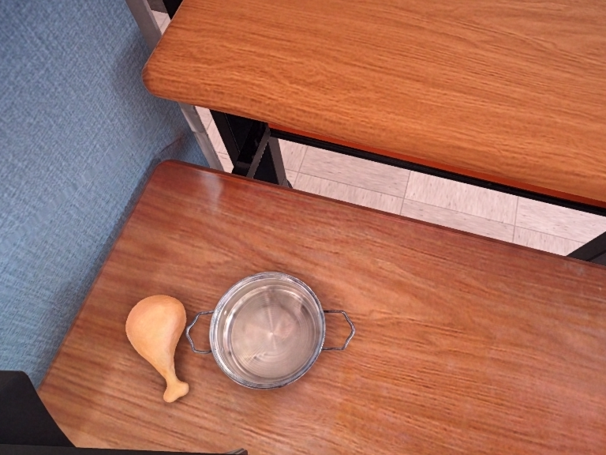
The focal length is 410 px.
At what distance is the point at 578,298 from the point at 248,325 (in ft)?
1.039

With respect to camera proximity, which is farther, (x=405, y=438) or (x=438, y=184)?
(x=438, y=184)

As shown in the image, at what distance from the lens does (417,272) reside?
1.310ft

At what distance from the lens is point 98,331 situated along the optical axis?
400mm

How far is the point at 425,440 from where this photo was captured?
343 mm

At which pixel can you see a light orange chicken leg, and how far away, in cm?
(158,326), 36.3 cm

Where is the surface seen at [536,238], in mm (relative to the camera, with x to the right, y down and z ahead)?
(623, 30, 1051)

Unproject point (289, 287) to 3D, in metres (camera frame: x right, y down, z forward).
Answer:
(-0.012, 0.058, 0.397)

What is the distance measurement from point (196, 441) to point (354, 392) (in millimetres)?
140

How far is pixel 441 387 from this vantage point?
35.8 cm

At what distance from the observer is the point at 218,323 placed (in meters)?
0.370

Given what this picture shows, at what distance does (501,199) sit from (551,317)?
809 millimetres

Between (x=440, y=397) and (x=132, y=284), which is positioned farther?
(x=132, y=284)

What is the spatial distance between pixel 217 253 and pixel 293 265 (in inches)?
3.08

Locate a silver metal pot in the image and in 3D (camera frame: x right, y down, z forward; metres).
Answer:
(277,327), at (-0.023, 0.093, 0.388)

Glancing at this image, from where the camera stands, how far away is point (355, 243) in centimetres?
41.5

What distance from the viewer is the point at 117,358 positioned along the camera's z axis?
0.390 meters

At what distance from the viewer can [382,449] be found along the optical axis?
0.344 meters

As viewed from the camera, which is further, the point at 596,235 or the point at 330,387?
the point at 596,235
